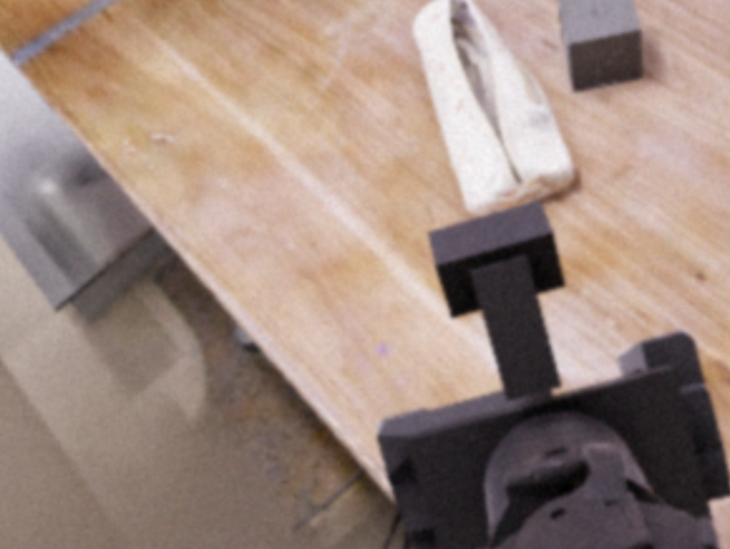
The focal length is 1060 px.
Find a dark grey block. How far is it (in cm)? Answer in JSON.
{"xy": [595, 36], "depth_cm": 77.5}
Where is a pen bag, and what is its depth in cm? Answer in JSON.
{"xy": [479, 112], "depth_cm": 77.5}
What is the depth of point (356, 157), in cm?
83.5
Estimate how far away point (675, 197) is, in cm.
75.4
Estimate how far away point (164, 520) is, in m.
1.679
